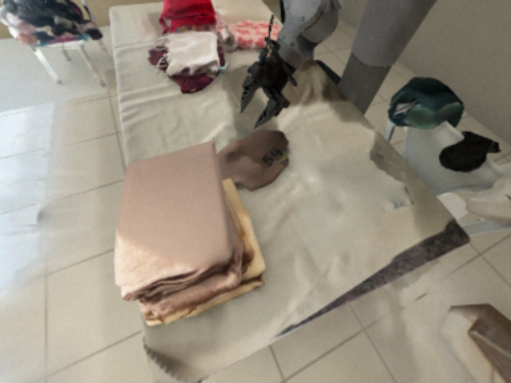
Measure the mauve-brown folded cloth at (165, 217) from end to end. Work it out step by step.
Real span ≈ 21.2 cm
Edge pixels: (154, 156), (180, 289)
Span in pixels = √((180 - 154)² + (289 - 156)²) = 136 px
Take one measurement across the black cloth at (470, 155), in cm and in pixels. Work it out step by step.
Real span ≈ 7.0 cm
Edge pixels: (459, 141), (480, 167)
Span in pixels = √((480 - 459)² + (167 - 141)²) = 33 px
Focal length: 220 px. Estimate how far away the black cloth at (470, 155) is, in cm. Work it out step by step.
Distance = focal length · real span / span in pixels = 220 · 7.0 / 33 = 46.7 cm
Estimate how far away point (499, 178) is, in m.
0.468
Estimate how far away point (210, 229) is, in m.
0.317
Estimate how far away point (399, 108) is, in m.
0.570
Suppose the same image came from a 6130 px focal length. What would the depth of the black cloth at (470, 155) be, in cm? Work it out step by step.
Distance = focal length · real span / span in pixels = 6130 · 7.0 / 33 = 1300.3 cm
